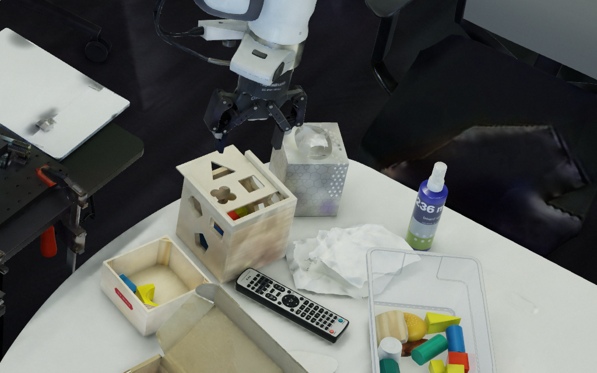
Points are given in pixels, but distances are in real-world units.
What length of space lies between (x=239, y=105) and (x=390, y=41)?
1.311m

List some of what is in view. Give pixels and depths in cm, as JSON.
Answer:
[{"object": "spray bottle", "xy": [424, 225], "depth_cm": 300.7}, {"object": "black silver remote control", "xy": [260, 281], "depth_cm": 290.8}, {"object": "blue cylinder", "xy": [451, 334], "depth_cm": 288.2}, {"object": "wooden shape sorter box", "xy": [261, 236], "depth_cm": 290.2}]

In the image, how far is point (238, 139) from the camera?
14.237 ft

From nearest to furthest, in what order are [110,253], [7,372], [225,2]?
[225,2], [7,372], [110,253]

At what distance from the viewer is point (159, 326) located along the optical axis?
2.812 m

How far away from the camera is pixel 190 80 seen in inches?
176.33

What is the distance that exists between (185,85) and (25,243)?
1.773 m

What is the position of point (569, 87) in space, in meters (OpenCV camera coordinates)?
(0.595, -0.217, 3.747)

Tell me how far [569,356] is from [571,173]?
728 mm

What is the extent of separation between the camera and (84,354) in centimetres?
275.9

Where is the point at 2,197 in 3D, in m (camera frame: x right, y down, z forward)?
(-0.480, 0.018, 2.766)

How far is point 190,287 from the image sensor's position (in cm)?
288.9

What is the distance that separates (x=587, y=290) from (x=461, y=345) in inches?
12.65

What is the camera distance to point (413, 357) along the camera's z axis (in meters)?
2.855

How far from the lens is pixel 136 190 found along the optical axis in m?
4.145

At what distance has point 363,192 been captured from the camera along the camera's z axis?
3149mm

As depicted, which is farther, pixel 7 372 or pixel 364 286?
pixel 364 286

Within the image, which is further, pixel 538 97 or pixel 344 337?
pixel 538 97
